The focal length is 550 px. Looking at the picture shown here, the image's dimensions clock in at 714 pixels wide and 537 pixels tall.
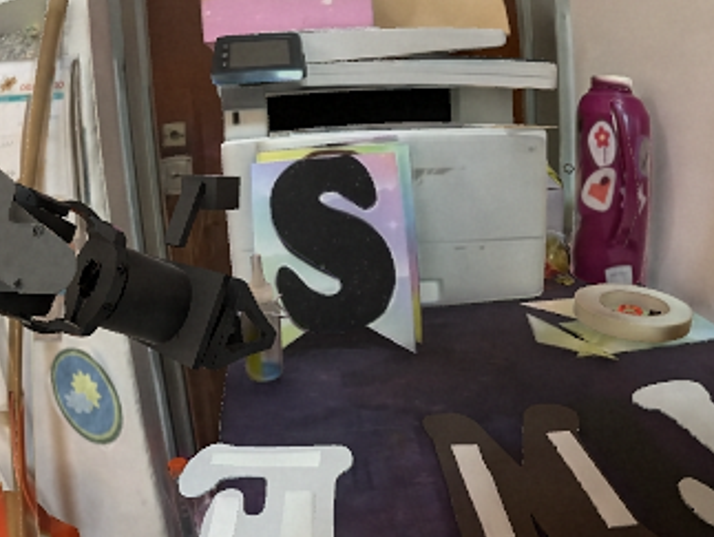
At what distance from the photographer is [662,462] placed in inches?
12.94

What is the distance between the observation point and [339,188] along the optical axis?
1.798ft

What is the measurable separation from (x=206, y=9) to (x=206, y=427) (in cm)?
82.2

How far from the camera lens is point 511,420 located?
1.300 feet

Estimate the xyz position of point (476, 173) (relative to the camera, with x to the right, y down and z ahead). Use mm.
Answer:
(134, -105, 601)

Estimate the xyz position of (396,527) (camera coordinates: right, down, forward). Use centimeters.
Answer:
(2.6, 14.6, 29.1)

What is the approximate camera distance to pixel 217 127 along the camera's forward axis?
93.7cm

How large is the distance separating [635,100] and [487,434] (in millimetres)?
497

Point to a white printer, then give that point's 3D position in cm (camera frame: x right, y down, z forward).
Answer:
[494,204], at (15.6, -7.3, 61.3)

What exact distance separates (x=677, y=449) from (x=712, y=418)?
60 millimetres

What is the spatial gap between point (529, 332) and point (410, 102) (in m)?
0.37

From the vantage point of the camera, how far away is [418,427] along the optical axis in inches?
15.49

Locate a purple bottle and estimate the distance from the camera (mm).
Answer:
[624, 204], 655 mm

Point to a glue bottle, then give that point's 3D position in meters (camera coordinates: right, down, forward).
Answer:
(255,367), at (-0.083, 0.082, 0.445)

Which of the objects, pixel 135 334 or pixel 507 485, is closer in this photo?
pixel 507 485

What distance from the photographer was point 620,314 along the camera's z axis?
535 millimetres

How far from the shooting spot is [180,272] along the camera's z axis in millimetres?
363

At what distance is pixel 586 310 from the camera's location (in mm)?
552

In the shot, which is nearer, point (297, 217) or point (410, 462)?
point (410, 462)
